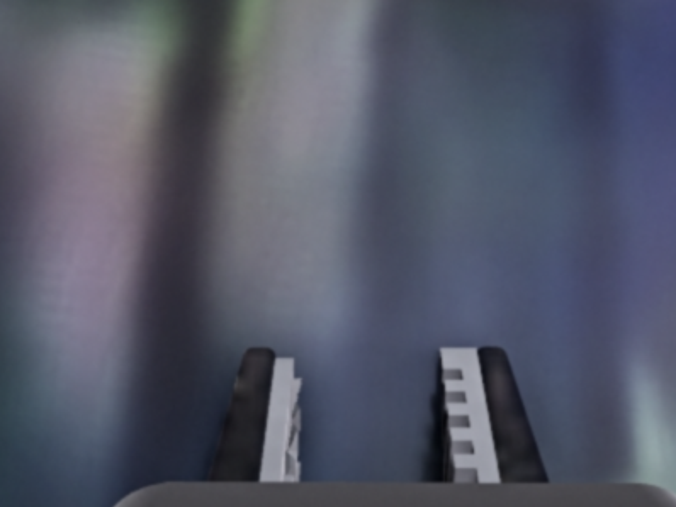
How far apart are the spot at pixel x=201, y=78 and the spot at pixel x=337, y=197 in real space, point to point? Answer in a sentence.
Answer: The distance is about 23 millimeters.
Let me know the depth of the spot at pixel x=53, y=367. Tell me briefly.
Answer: About 112 millimeters.
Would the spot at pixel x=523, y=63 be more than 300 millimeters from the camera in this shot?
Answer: nope
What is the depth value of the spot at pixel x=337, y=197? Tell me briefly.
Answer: About 120 millimeters.
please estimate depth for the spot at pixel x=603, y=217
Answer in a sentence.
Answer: It's about 121 millimeters away.
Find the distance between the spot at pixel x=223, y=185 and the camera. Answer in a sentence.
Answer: It's roughly 120 millimeters from the lens.
